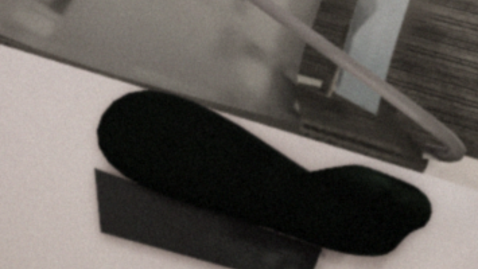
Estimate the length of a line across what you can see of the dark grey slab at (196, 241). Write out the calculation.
Physical size ≈ 10.2 cm
Edges: (191, 258), (207, 211)
Apparent size = √((207 − 191)² + (258 − 211)²) = 50 px
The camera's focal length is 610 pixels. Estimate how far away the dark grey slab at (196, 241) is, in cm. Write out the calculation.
Distance from the camera = focal length × physical size / apparent size = 610 × 10.2 / 50 = 124.4 cm
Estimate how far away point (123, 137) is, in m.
1.309
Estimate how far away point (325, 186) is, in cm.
121.8
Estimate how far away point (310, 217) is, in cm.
121.2
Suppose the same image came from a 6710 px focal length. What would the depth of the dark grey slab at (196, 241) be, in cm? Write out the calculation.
Distance from the camera = focal length × physical size / apparent size = 6710 × 10.2 / 50 = 1368.8 cm
